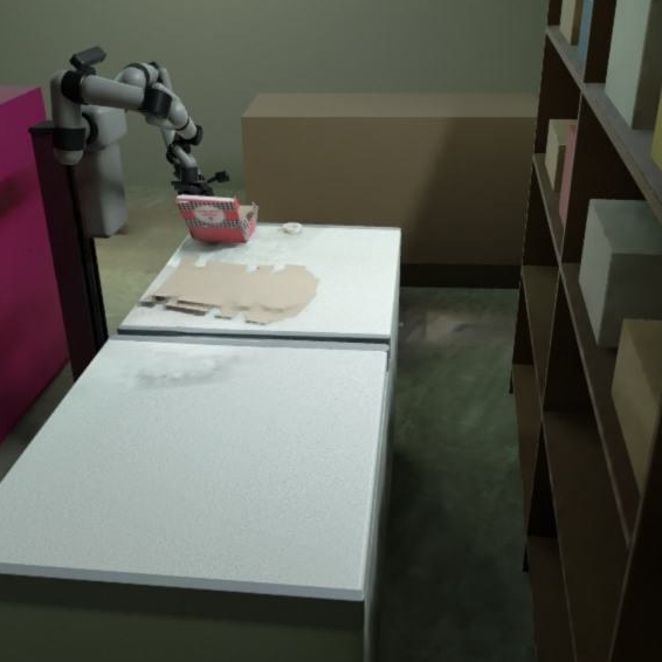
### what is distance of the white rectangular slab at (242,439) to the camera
167 centimetres

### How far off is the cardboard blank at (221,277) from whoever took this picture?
241 centimetres

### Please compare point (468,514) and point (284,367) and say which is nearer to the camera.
point (284,367)

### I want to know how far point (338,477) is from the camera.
155 centimetres

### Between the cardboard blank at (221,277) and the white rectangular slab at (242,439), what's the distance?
84 centimetres

